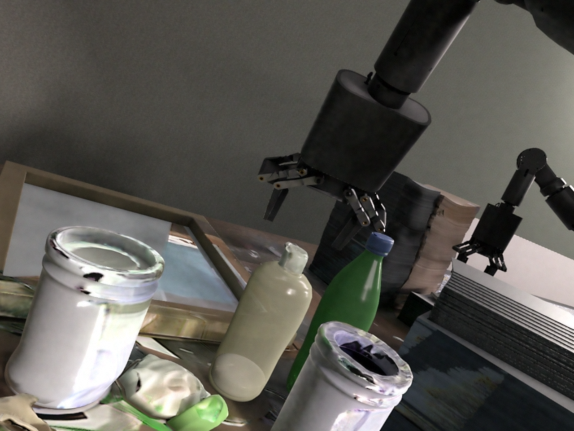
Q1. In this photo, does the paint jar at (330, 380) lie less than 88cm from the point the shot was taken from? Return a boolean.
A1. True

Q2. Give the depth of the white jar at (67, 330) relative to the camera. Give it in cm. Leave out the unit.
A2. 39.4

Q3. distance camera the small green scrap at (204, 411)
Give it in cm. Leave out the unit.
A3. 44.7

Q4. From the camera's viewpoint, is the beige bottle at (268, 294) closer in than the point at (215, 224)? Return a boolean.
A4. True

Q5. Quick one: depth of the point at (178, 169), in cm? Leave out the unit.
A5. 128.6

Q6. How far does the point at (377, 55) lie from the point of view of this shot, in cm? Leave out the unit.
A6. 144.3

